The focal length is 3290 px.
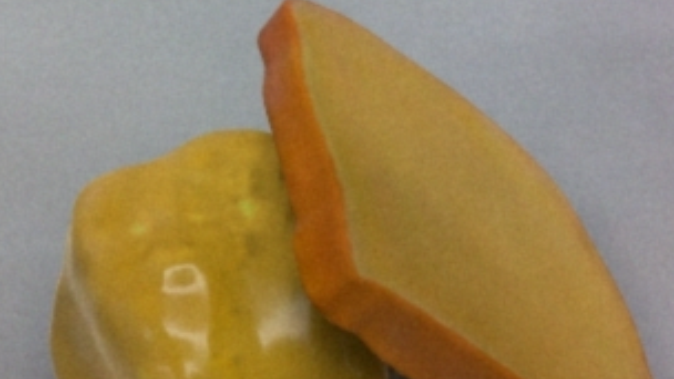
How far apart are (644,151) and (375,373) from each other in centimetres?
18.3

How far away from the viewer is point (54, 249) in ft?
2.723

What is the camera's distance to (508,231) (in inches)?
30.79

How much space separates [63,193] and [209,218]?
12.3 cm

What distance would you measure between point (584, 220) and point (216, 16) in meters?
0.135

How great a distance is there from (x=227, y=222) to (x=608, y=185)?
163 mm

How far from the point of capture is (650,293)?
32.57 inches

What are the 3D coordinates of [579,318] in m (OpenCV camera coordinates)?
(0.057, 0.030, 0.776)

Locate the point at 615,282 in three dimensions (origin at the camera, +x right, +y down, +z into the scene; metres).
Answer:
(0.069, 0.023, 0.818)

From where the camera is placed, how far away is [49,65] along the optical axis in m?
0.902

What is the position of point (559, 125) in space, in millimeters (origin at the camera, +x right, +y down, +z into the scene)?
(60, -17, 889)

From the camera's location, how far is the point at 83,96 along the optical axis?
2.918ft

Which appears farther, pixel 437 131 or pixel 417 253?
pixel 437 131

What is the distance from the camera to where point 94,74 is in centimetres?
89.9

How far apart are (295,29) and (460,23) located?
15.9 cm

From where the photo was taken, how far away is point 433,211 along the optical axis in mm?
753

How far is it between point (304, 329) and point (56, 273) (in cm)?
12.1

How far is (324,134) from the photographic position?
742 millimetres

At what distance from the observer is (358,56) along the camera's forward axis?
0.797m
